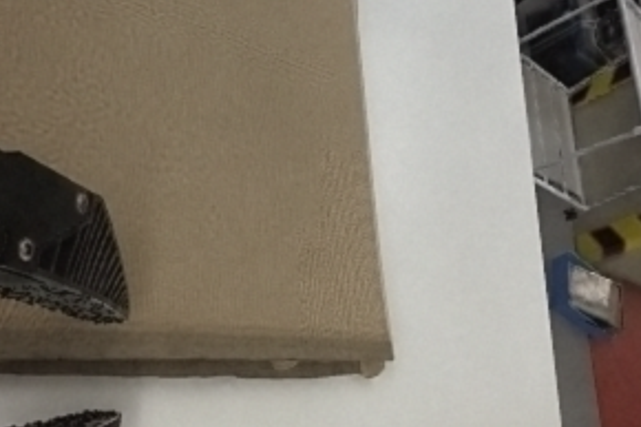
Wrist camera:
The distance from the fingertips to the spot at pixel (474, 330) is 0.222 metres.
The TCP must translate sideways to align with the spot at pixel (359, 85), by 0.073 metres right.
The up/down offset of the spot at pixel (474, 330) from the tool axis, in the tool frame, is 0.023 metres up.
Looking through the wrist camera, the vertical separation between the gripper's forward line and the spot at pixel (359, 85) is 0.161 metres up.
